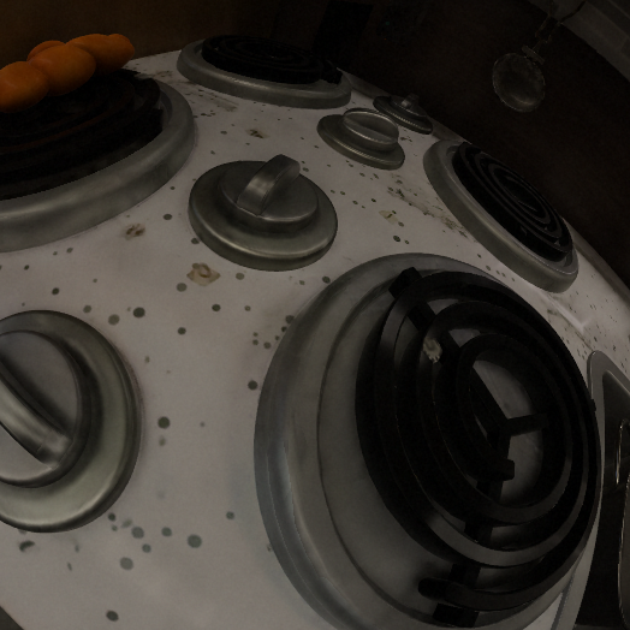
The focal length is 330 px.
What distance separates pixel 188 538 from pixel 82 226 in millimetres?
90

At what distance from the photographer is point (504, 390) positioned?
0.311 ft

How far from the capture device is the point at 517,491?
76 mm

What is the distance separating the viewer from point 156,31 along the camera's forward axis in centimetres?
15.5

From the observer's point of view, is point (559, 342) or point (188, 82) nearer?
point (559, 342)

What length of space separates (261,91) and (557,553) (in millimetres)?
245

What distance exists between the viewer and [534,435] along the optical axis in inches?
3.49

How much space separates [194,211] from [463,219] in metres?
0.13

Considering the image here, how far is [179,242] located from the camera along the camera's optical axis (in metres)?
0.09

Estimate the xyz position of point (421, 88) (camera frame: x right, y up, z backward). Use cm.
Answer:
(10.0, 20.6, -23.9)

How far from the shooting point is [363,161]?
0.499 ft

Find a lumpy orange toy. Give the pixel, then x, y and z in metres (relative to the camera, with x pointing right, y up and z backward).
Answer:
(29,78), at (-0.106, 0.084, -0.064)

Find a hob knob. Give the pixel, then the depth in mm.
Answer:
[51,399], 49 mm

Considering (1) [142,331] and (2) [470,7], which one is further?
(2) [470,7]

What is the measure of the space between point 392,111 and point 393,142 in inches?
3.16

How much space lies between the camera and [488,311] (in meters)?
0.09

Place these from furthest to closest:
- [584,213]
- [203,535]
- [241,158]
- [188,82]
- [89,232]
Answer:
[584,213] > [188,82] > [241,158] > [89,232] > [203,535]

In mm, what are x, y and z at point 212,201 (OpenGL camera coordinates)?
(-33, 36, -97)

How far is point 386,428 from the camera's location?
2.48 inches
